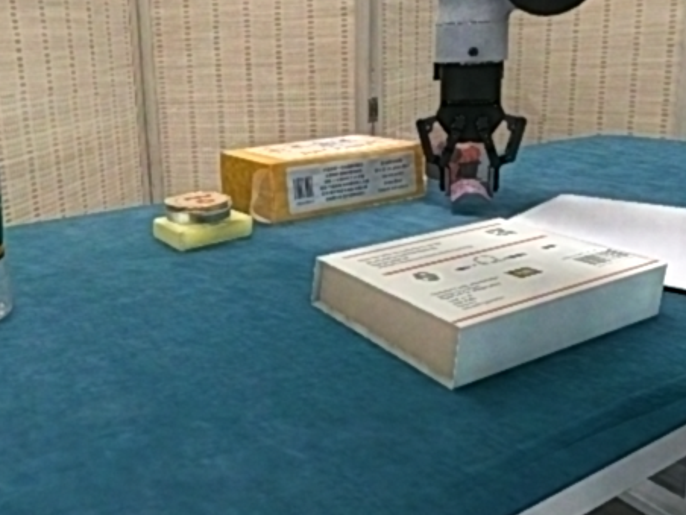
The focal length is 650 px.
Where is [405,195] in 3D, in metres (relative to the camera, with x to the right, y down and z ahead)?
(0.082, -0.091, 0.907)

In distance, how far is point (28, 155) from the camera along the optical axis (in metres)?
1.015

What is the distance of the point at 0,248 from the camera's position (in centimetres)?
50.4

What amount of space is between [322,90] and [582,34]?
2.084 ft

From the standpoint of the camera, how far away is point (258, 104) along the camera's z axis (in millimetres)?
1352

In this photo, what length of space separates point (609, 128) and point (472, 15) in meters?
0.898

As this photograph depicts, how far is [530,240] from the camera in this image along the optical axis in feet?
1.890

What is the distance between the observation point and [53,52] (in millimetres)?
1048

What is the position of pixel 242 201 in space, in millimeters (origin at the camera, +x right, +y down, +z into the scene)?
(-138, -78, 850)

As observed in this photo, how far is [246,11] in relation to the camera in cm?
129.1

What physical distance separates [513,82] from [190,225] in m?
1.205

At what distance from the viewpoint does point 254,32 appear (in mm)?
1305

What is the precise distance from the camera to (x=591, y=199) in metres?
0.871
